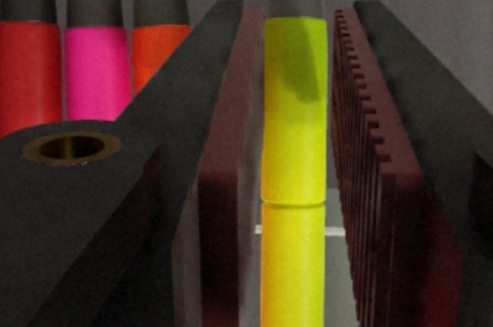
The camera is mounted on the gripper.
* **point [268, 210] lateral position vs fingertips:** 0.005 meters to the left.
* **Own-frame vertical TCP shift toward point [268, 210]:** Down.
* **point [268, 210] axial distance ahead of gripper:** 0.005 meters.
